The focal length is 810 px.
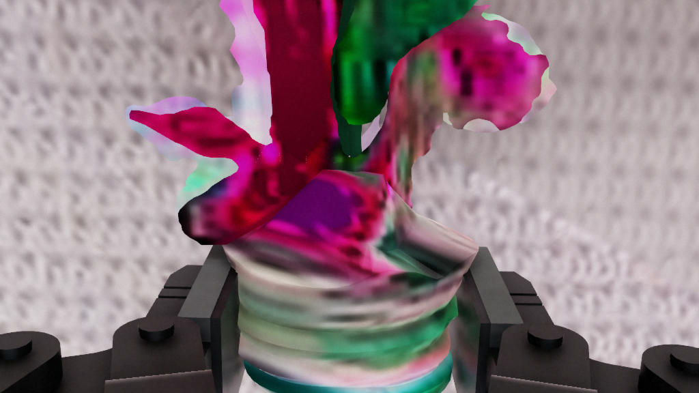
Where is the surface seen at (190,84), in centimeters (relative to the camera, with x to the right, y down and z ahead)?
(-4.0, -2.8, 20.4)

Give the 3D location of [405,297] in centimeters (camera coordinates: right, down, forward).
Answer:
(0.9, 1.6, 13.1)

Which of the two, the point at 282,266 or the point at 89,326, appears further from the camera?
the point at 89,326

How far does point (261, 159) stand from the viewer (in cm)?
13.8

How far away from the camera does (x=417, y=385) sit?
13.9 cm

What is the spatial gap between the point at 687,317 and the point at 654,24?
8.1cm

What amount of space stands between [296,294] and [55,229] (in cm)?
11.1

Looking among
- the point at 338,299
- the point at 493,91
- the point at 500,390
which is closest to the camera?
the point at 500,390

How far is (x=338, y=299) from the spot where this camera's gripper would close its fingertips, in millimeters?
27

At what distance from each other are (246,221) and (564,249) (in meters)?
0.107

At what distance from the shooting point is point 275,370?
13.5 cm

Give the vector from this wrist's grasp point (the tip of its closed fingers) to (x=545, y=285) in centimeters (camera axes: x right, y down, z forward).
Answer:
(5.3, 0.4, 6.5)

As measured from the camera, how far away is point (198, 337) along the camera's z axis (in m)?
0.113

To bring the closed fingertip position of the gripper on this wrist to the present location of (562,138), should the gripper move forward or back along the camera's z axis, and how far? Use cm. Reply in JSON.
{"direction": "forward", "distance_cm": 5.3}

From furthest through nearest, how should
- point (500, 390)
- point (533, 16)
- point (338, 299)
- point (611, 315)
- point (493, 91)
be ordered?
1. point (611, 315)
2. point (533, 16)
3. point (493, 91)
4. point (338, 299)
5. point (500, 390)

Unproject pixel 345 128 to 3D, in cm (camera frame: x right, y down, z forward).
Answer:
(-0.1, -1.2, 14.1)

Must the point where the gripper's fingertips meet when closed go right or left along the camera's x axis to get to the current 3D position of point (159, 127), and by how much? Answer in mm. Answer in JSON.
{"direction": "left", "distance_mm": 32}

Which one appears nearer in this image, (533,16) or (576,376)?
(576,376)

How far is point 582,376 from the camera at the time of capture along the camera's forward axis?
0.105 m

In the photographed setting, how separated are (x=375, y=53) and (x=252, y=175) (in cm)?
3.0

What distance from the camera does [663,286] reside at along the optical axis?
8.65 inches

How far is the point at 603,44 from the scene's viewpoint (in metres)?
0.200

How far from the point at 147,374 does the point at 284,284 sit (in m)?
0.032

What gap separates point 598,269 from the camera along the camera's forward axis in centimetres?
21.8

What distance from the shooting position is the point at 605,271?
0.218m

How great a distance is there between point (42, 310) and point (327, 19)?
0.444ft

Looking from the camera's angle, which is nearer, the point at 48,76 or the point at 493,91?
the point at 493,91
